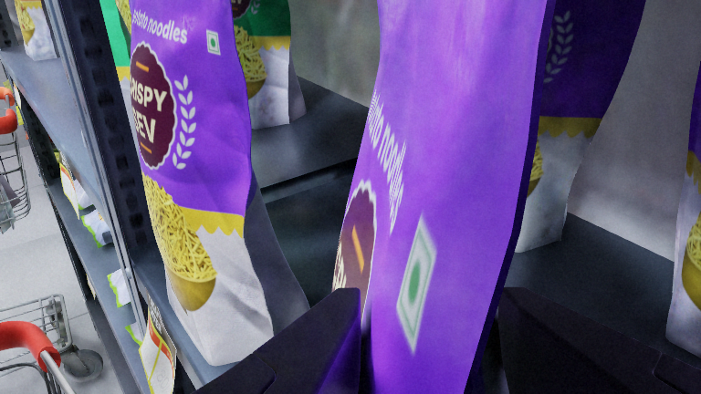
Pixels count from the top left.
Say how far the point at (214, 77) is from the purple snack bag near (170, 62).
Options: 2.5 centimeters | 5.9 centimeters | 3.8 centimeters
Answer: 3.8 centimeters
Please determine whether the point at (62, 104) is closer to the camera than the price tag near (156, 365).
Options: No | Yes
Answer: No
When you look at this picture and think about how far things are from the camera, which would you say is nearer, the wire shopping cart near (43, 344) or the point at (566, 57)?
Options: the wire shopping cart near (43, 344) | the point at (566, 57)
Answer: the point at (566, 57)
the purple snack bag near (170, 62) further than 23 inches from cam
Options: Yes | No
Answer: No
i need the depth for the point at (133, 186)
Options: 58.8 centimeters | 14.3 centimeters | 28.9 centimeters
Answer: 58.8 centimeters
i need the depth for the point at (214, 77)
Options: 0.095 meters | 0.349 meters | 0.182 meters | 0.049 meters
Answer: 0.349 meters
